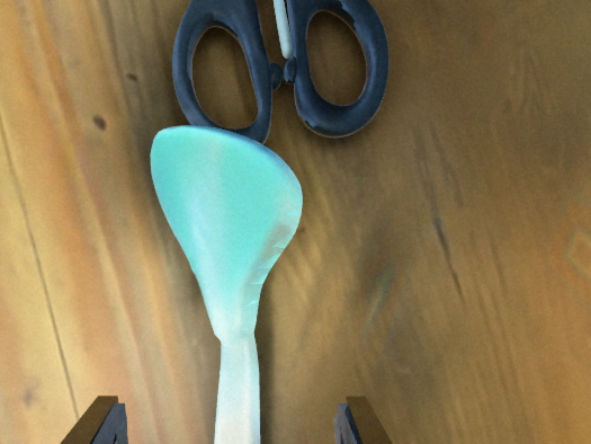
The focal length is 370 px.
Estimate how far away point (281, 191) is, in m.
0.100
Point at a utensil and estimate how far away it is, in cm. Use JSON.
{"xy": [251, 195], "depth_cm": 10.0}
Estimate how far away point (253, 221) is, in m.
0.100
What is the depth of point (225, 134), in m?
0.103
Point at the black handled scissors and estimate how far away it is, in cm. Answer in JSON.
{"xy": [227, 0], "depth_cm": 11.5}
